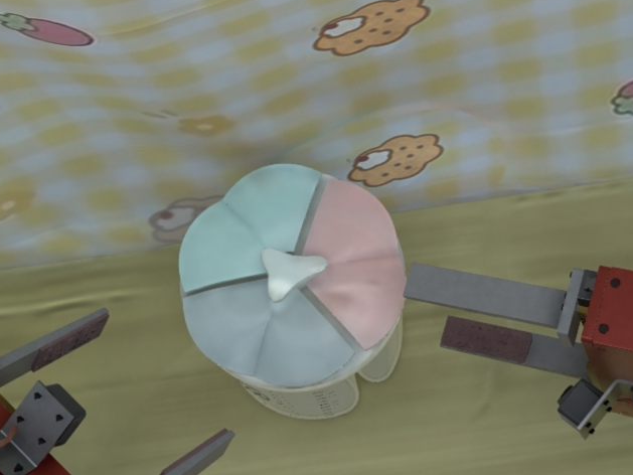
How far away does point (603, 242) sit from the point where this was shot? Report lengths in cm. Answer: about 104.3cm
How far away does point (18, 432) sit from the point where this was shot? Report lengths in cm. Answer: about 75.5cm
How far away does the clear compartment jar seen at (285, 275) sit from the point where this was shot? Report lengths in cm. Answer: about 89.4cm
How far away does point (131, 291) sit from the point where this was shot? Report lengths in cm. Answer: about 106.5cm
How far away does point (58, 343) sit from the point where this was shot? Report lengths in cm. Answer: about 83.7cm
